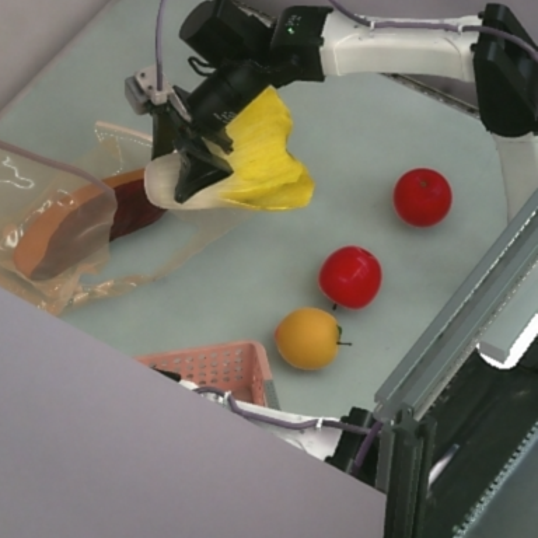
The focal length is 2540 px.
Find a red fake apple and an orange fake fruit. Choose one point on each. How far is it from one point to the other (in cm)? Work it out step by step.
Red fake apple: pixel (429, 199), depth ≈ 321.0 cm
Orange fake fruit: pixel (313, 350), depth ≈ 306.5 cm
Offset in the image plane ≈ 24.2 cm
Depth offset = 321.0 - 306.5 = 14.5 cm
Total distance = √(offset in the image plane² + depth offset²) = √(24.2² + 14.5²) = 28.2 cm
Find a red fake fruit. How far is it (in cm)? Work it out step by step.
Location: (348, 286)
Opposite edges: (335, 251), (368, 305)
Size in pixels = √((368 - 335)² + (305 - 251)²) = 63 px
True size ≈ 7.8 cm
Depth = focal length · true size / size in pixels = 2540 · 7.8 / 63 = 314.5 cm
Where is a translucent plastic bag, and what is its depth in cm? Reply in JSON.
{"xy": [45, 237], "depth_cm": 293.9}
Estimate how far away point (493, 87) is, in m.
2.824
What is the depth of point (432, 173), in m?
3.235
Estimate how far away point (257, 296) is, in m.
3.193
